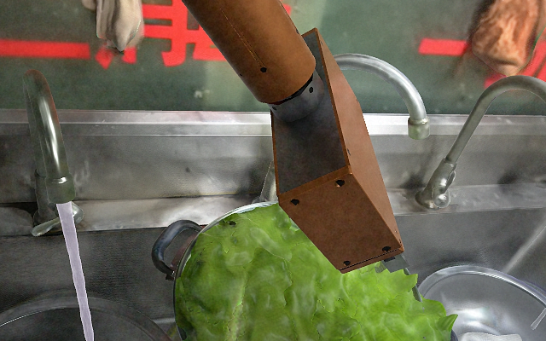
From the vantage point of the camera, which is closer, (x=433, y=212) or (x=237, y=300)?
(x=237, y=300)

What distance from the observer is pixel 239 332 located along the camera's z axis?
0.45 m

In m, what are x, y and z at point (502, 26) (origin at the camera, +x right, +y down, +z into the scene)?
(0.323, -0.203, 0.655)

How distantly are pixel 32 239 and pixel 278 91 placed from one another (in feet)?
1.57

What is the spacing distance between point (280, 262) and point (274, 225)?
68 millimetres

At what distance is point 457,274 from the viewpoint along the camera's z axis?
862mm

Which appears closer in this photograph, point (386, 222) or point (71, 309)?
point (386, 222)

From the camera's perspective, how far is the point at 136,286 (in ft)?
2.35

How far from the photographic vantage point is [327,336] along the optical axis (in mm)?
476

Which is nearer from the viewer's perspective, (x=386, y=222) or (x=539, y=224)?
(x=386, y=222)

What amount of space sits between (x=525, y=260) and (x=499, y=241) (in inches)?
3.71

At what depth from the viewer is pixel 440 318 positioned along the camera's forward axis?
19.47 inches

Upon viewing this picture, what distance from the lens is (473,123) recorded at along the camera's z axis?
0.67 metres

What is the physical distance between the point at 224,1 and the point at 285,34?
0.129ft

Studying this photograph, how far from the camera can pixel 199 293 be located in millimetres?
470

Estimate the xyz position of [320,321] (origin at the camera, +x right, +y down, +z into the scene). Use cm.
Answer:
(4.9, 15.7, 48.2)

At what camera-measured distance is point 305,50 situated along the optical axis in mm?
267

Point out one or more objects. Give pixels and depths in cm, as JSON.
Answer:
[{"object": "metal tap", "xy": [493, 89], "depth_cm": 63.1}]
